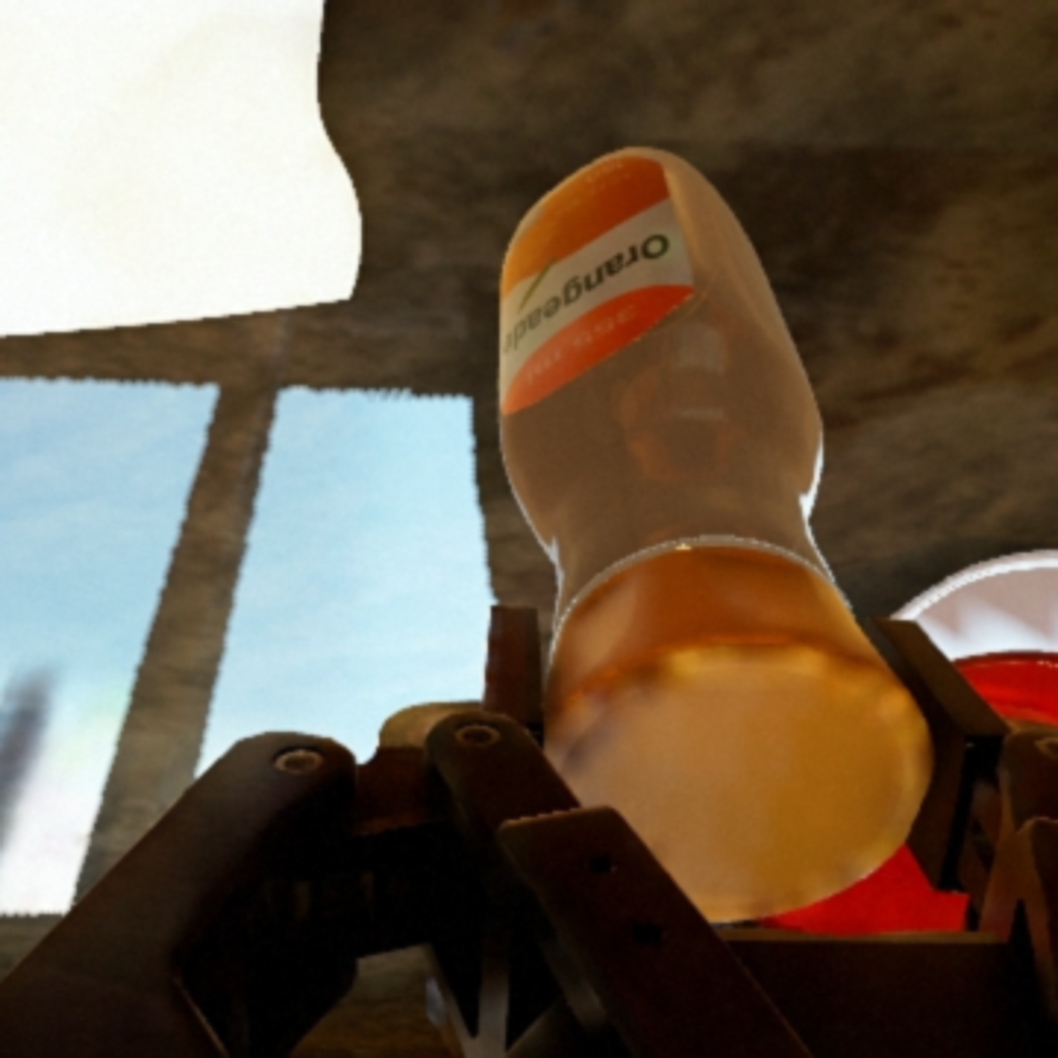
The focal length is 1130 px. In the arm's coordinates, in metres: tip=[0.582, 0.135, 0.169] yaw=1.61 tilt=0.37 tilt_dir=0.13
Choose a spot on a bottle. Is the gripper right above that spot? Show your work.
Bottle: pixel (709, 409)
Where the gripper would land: (602, 229)
Error right in the picture: about 0.004 m
Error up in the picture: about 0.025 m (as if seen from straight overhead; perspective puts the point's pixel below the landing spot)
Picture right, in the arm's axes = (cos(yaw), sin(yaw)) = (cos(1.61), sin(1.61)) = (-0.039, 0.999)
Picture up, in the arm's axes = (-sin(yaw), cos(yaw)) = (-0.999, -0.039)
Move = error right * picture right + error up * picture up = 0.004 * (-0.039, 0.999) + 0.025 * (-0.999, -0.039) = (-0.025, 0.003) m
Target = tip + move = (0.582, 0.135) + (-0.025, 0.003) = (0.557, 0.138) m
Distance to move = sqrt((-0.025)^2 + 0.003^2) = 0.025 m
Lined up (within 0.02 m)? 0.025 >= 0.02, so no
